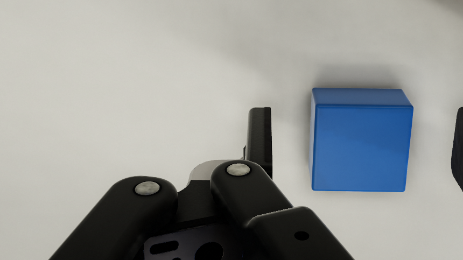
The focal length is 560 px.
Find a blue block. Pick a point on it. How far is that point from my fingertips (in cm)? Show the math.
Where the fingertips would meet: at (360, 131), depth ~ 16.9 cm
Blue block: at (356, 142), depth ~ 16.8 cm
Forward = object depth - fingertip depth = 16.8 - 16.9 = -0.1 cm
Right of the fingertips ~ -0.1 cm
Down from the fingertips ~ 0.3 cm
Distance = sqrt(forward**2 + right**2 + down**2) = sqrt((-0.1)**2 + (-0.1)**2 + 0.3**2) = 0.3 cm
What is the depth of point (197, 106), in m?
0.182
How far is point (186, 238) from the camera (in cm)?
11.2
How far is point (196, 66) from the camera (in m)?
0.178
